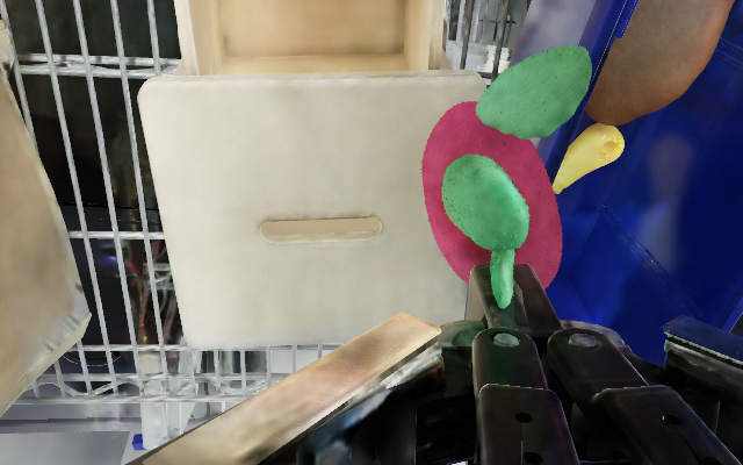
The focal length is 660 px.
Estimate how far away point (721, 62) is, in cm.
36.1
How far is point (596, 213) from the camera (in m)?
0.46
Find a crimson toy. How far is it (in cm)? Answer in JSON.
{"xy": [464, 204], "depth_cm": 14.0}
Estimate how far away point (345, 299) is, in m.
0.35
